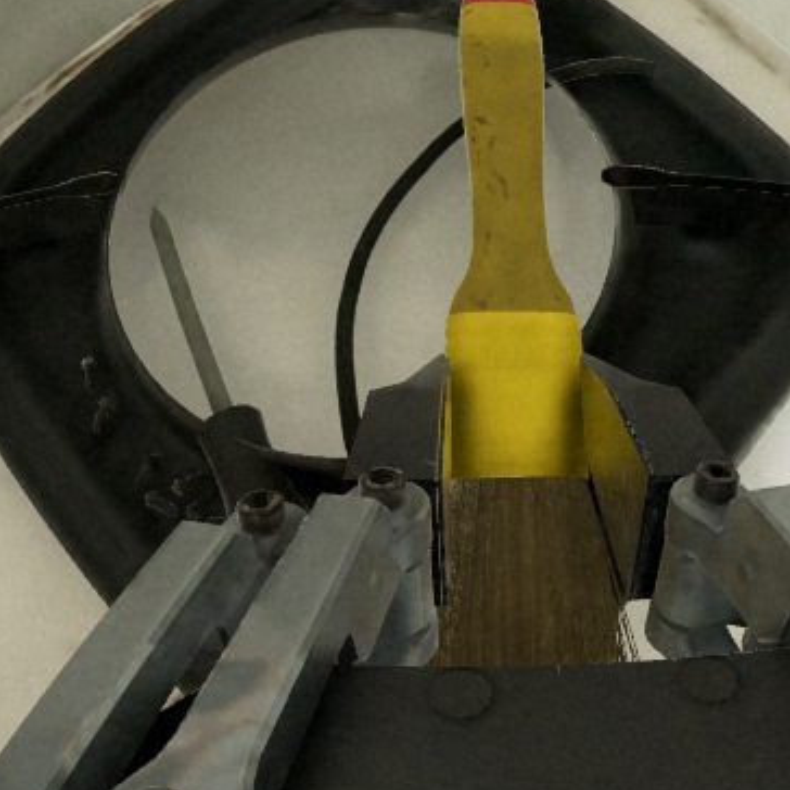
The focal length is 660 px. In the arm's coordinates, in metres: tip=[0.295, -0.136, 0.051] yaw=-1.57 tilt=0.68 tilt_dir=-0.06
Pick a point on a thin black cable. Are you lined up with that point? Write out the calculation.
Thin black cable: at (404, 185)
Going straight down, the gripper lands at: (501, 392)
Error right in the picture ≈ -0.024 m
Error up in the picture ≈ 0.054 m
Picture right, in the arm's axes = (cos(yaw), sin(yaw)) = (cos(-1.57), sin(-1.57)) = (0.001, -1.000)
Picture up, in the arm's axes = (-sin(yaw), cos(yaw)) = (1.000, 0.001)
Move = error right * picture right + error up * picture up = -0.024 * (0.001, -1.000) + 0.054 * (1.000, 0.001) = (0.054, 0.024) m
Target = tip + move = (0.295, -0.136) + (0.054, 0.024) = (0.349, -0.112) m
Length of the move = sqrt(0.054^2 + 0.024^2) = 0.059 m
Lined up (within 0.02 m)? 0.059 >= 0.02, so no
